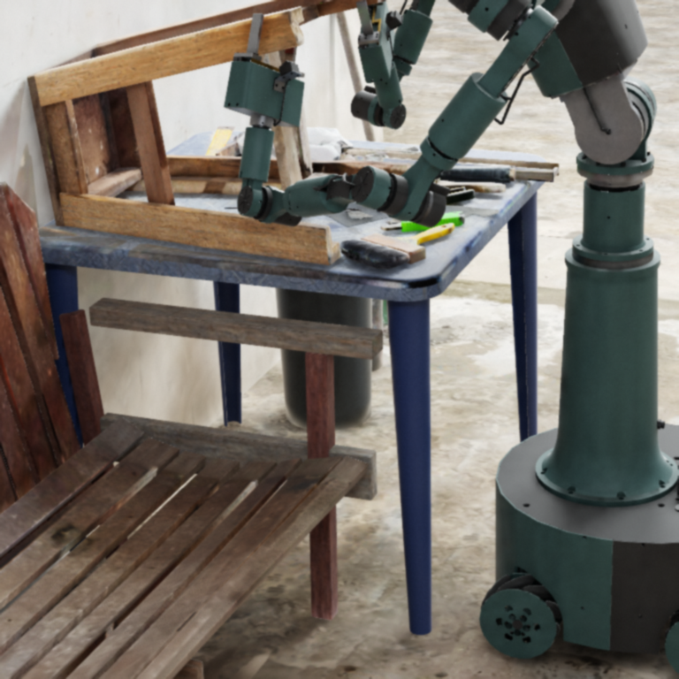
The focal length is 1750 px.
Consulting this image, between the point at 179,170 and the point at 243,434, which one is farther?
the point at 179,170

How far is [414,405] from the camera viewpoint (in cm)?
295.4

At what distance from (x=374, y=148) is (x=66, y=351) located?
2.650 feet

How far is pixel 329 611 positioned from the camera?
10.381ft

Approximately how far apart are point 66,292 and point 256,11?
24.07 inches

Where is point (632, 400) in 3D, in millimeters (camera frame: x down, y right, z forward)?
(102, 494, 2953)

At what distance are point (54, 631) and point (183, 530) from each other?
33.7 centimetres

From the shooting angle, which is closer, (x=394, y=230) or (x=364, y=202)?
(x=364, y=202)

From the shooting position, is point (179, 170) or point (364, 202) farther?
point (179, 170)

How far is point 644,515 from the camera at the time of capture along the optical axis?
2945 mm

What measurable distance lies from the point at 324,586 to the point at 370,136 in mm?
1631

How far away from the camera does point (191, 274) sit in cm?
299.0

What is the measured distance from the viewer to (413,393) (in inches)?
115.98

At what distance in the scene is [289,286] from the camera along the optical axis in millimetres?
2927

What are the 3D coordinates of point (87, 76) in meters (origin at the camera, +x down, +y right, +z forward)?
(-0.450, -0.431, 3.001)

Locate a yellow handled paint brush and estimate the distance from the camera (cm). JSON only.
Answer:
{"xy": [390, 257], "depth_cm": 287.6}

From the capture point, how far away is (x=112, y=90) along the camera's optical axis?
3.30m

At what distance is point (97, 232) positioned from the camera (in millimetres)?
3130
